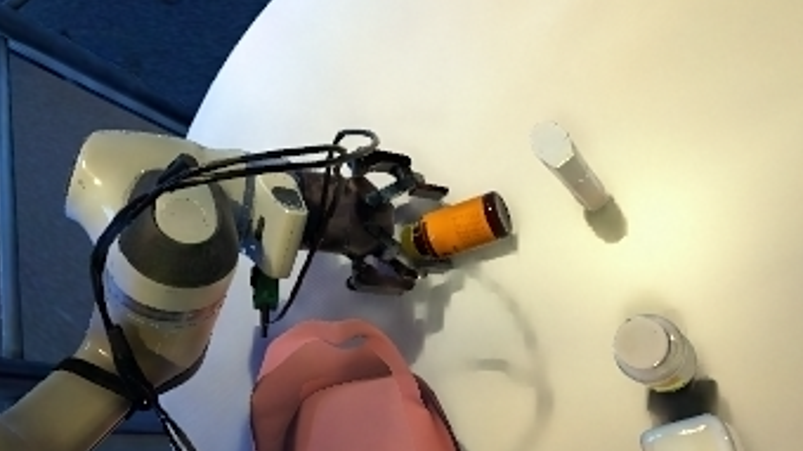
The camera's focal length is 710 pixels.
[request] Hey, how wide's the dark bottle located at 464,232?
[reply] 47 mm.
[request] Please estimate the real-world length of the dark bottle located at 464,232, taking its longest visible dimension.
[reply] 96 mm.
